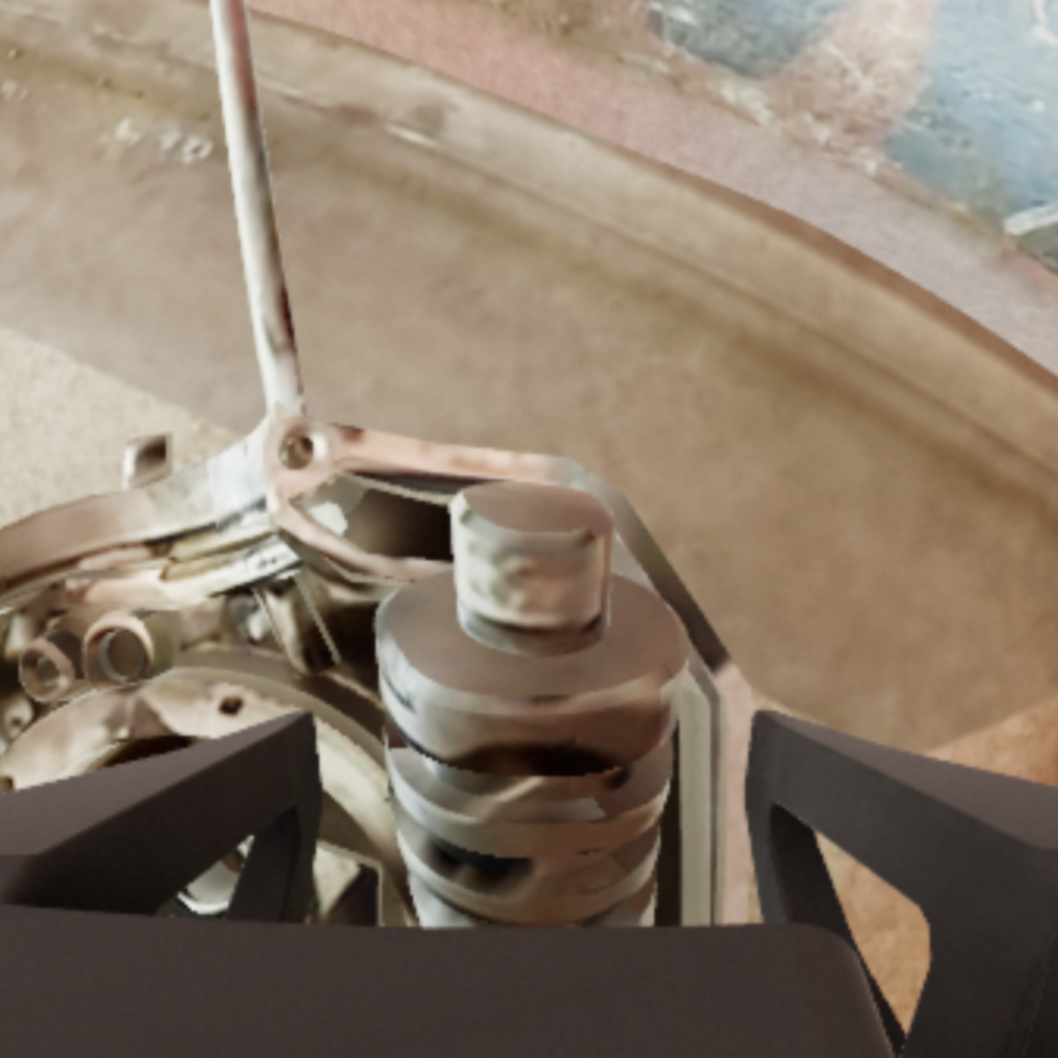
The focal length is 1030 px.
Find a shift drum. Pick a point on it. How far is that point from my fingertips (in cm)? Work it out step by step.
Where the fingertips would meet: at (534, 754), depth ≈ 13.7 cm
Shift drum: at (580, 699), depth ≈ 11.3 cm
Forward = object depth - fingertip depth = 11.3 - 13.7 = -2.4 cm
Right of the fingertips ≈ 0.5 cm
Down from the fingertips ≈ -0.8 cm
Straight-line distance = √(forward² + right² + down²) = √((-2.4)² + 0.5² + (-0.8)²) = 2.6 cm
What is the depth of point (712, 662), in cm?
15.0
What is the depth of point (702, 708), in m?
0.17
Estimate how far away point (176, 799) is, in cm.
8.4
